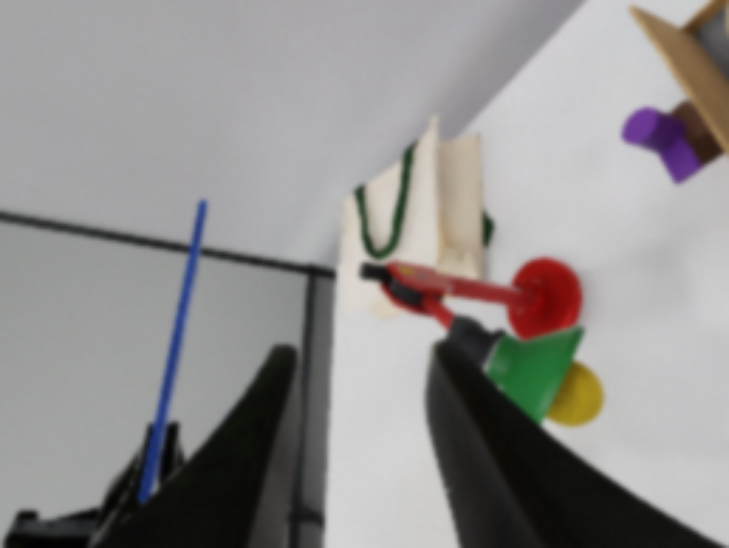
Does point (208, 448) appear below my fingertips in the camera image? Yes.
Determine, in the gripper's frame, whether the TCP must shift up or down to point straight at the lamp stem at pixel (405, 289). Down.
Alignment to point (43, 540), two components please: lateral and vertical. Left by 17.9 centimetres and down by 18.0 centimetres.
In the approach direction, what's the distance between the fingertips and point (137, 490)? 6.6 centimetres.
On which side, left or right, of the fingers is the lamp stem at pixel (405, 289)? Right.
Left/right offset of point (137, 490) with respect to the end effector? Left by 11.6 centimetres.
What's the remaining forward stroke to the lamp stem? 20.6 centimetres.
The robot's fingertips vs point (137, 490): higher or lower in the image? Higher.
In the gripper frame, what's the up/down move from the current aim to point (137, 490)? Down by 13.7 centimetres.
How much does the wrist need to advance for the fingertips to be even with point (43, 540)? 6.4 centimetres.
